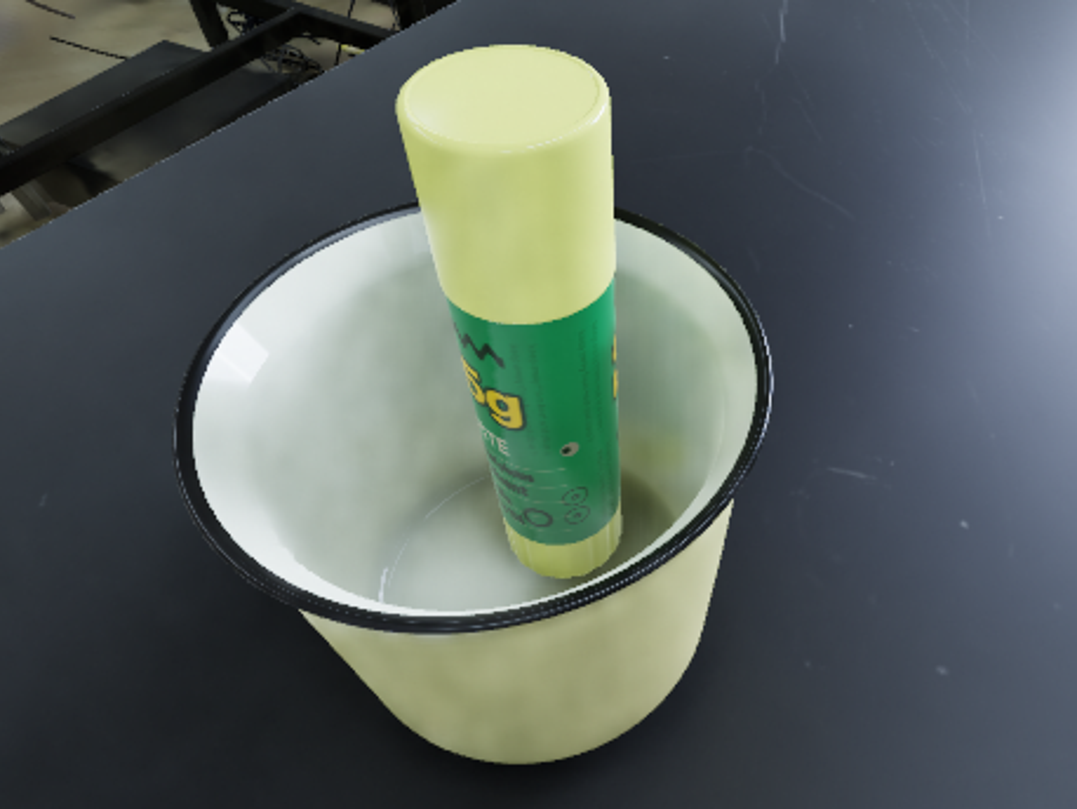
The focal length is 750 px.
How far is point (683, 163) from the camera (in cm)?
31.6
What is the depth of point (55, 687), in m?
0.179
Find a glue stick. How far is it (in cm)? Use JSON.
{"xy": [525, 417], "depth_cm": 13.9}
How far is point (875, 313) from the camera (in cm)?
26.2
